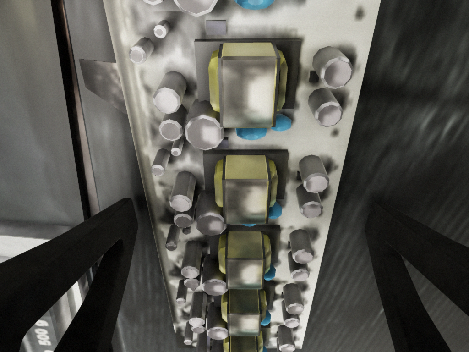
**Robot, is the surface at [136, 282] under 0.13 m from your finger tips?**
yes

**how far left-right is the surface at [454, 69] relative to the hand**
right: 0.058 m

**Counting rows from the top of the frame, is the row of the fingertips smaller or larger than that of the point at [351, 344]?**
smaller

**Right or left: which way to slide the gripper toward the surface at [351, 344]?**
right

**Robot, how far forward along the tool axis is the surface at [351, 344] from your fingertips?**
0.008 m

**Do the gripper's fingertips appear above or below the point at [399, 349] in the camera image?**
above

